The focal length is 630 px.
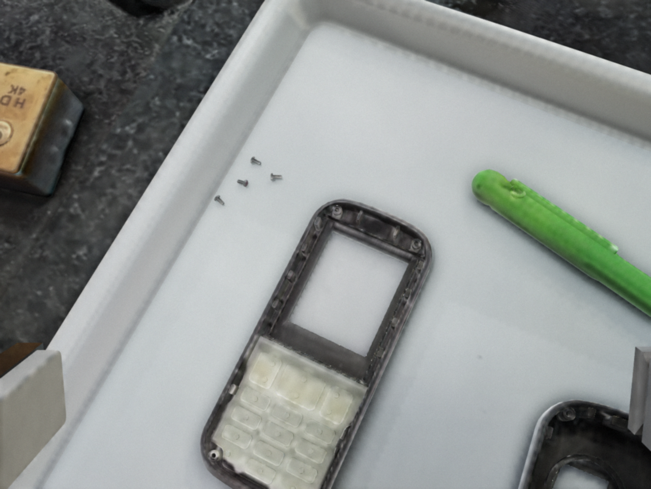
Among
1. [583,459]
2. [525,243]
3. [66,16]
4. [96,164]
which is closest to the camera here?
[583,459]

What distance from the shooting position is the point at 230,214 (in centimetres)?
23.5

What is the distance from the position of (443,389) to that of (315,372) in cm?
4.3

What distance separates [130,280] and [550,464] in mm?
151

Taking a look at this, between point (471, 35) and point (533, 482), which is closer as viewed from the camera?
point (533, 482)

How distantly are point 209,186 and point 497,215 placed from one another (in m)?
0.106

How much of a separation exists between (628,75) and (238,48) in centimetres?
14.0

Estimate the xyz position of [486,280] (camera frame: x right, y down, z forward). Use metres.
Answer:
(0.056, 0.012, 0.219)

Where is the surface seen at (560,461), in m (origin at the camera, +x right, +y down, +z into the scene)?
(0.073, 0.067, 0.196)

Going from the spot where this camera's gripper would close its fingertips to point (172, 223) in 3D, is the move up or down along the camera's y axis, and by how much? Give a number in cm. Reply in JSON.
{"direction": "up", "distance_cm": 2.7}

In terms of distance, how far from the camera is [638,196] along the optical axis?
0.223m

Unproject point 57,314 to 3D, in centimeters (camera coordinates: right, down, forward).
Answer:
(-9.9, 2.6, 23.3)

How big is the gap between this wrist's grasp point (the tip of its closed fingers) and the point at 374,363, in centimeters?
12.5

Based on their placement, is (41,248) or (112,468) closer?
(112,468)

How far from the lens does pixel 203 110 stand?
231mm

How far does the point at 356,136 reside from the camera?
240mm

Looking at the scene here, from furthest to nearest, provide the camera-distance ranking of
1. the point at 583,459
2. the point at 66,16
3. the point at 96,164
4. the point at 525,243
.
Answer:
the point at 66,16
the point at 96,164
the point at 525,243
the point at 583,459

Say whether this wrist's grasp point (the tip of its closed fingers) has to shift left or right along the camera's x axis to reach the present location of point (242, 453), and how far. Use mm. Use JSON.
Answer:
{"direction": "left", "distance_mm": 30}

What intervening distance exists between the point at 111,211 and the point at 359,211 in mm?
96

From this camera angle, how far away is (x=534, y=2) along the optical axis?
0.254m

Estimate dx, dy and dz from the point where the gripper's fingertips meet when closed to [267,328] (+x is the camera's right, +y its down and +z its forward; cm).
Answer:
(-2.3, 0.9, 13.0)

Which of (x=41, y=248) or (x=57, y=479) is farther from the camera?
(x=41, y=248)

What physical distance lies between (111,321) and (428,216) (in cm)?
11.7

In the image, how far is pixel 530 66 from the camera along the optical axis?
0.230 meters

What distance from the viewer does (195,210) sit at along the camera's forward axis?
0.769ft

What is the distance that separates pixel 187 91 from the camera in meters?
0.257

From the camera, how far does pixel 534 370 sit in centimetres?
20.9
